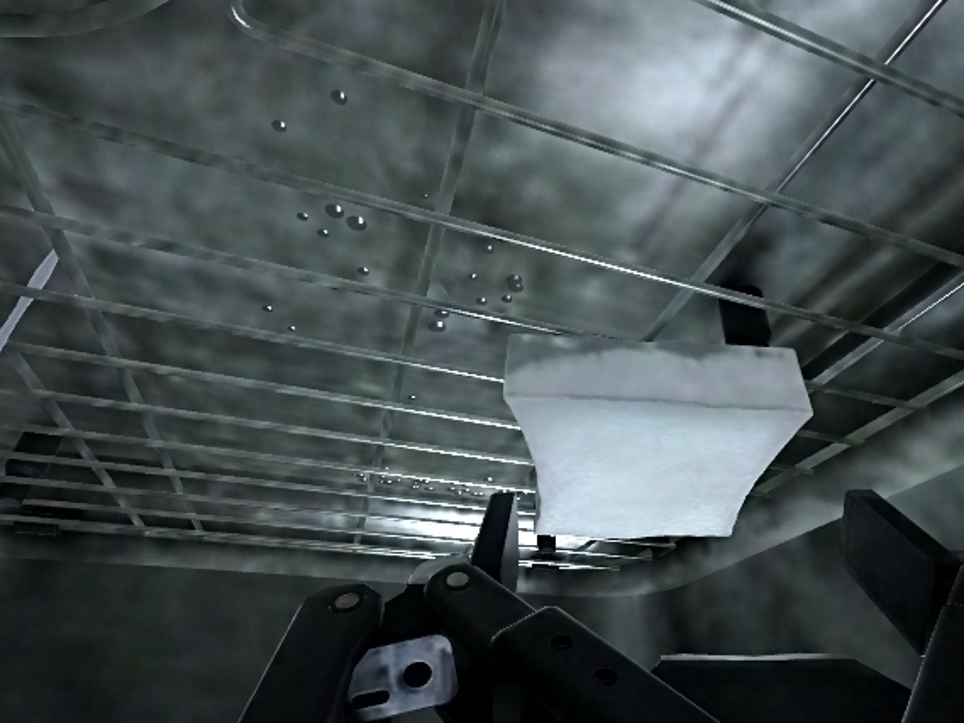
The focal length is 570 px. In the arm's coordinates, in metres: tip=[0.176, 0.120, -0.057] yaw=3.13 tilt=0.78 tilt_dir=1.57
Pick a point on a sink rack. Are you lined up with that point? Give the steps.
Sink rack: pixel (27, 468)
Where the gripper would land if lowered vertically: (668, 471)
Offset right in the picture: about -0.258 m
Offset up in the picture: about -0.064 m
Picture right, in the arm's axes = (cos(yaw), sin(yaw)) = (cos(3.13), sin(3.13)) = (-1.000, 0.012)
Picture up, in the arm's axes = (-sin(yaw), cos(yaw)) = (-0.012, -1.000)
Move = offset right * picture right + offset up * picture up = -0.258 * (-1.000, 0.012) + (-0.064) * (-0.012, -1.000) = (0.259, 0.061) m
Goal = tip + move = (0.176, 0.120) + (0.259, 0.061) = (0.435, 0.181) m
Length of the move = sqrt(0.259^2 + 0.061^2) = 0.266 m
Lined up (within 0.02 m)? 0.266 >= 0.02, so no
